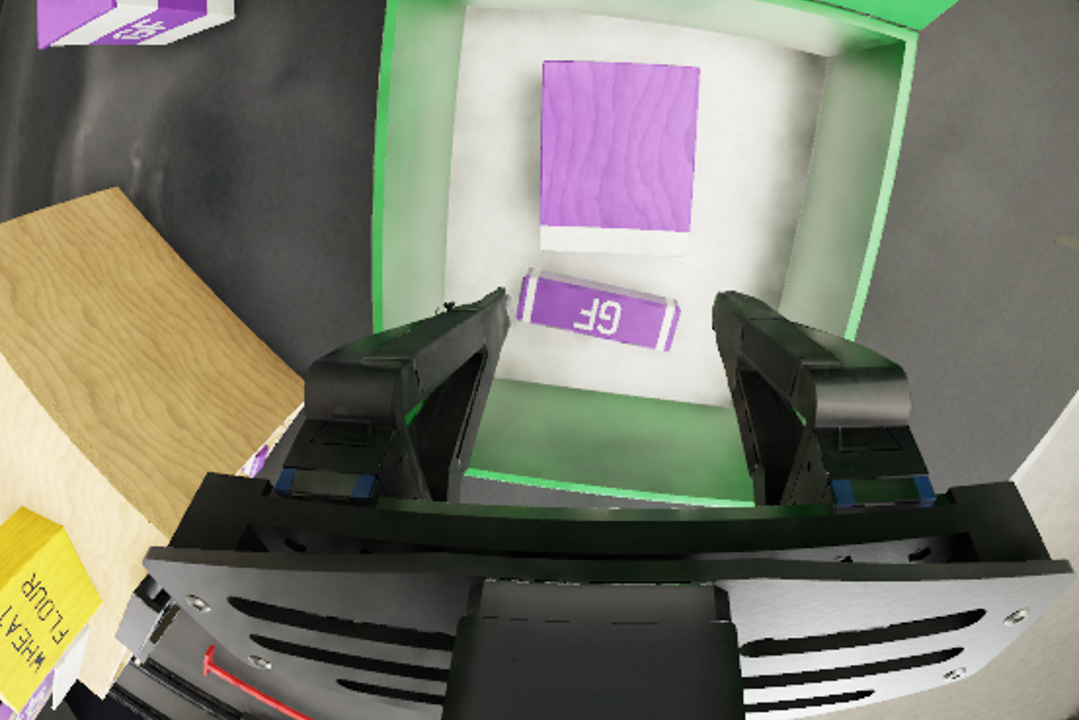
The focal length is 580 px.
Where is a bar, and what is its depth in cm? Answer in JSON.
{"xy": [615, 315], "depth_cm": 22.9}
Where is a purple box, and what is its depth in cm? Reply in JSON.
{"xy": [588, 200], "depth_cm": 19.3}
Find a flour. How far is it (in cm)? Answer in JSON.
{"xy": [47, 574], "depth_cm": 15.6}
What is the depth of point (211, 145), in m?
0.23
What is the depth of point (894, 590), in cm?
6.1
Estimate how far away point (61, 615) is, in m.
0.16
